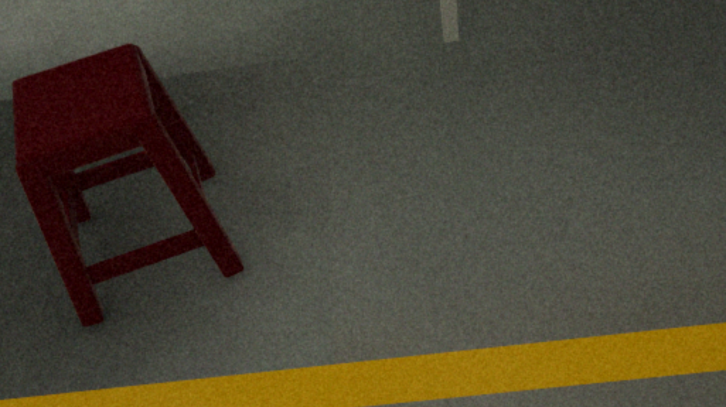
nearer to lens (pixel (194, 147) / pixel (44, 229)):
pixel (44, 229)
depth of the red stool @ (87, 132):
4.8 feet
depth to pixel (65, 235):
5.1 feet
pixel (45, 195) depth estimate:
4.9 feet
